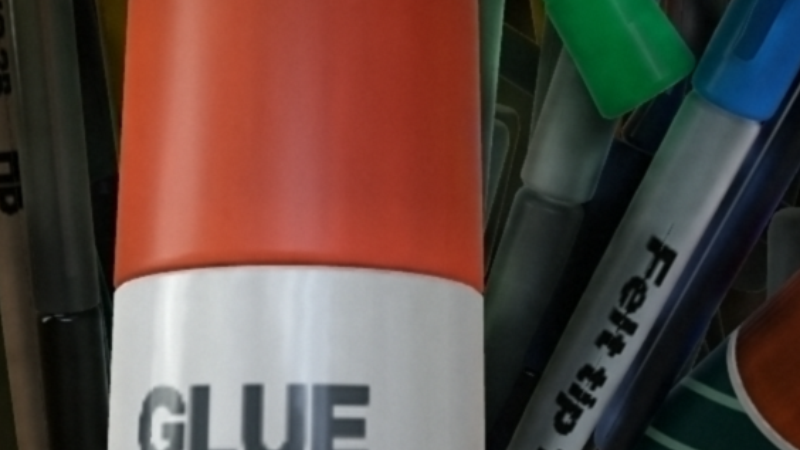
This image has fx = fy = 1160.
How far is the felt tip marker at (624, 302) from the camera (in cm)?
16.8
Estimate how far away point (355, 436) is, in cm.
7.1
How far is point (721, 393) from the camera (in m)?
0.164
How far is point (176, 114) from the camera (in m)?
0.076
